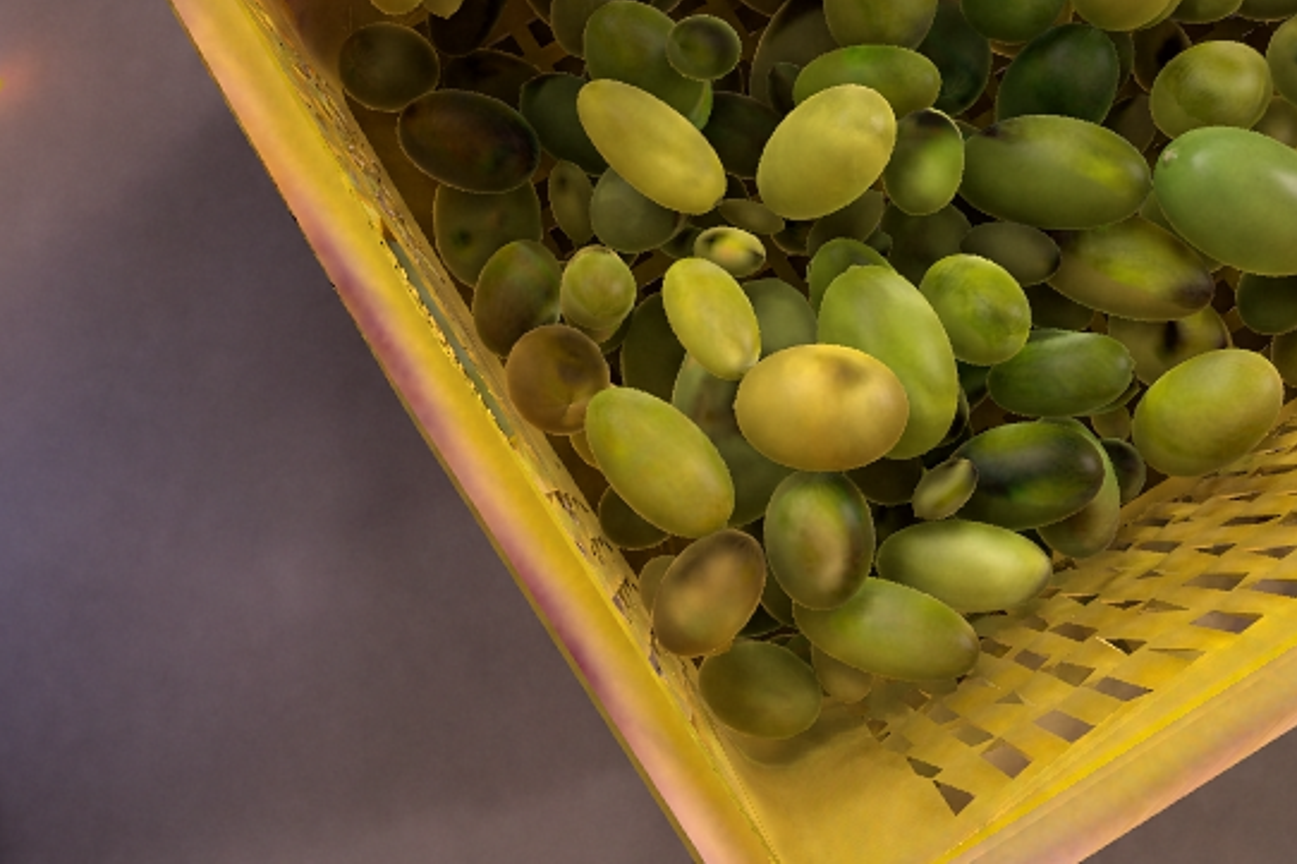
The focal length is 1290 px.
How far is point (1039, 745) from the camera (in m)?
0.304
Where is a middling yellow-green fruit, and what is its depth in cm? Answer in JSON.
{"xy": [1188, 422], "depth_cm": 45.9}
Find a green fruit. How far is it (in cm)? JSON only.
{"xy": [1283, 226], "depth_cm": 42.5}
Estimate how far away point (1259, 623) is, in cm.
29.5
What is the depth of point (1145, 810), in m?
0.264
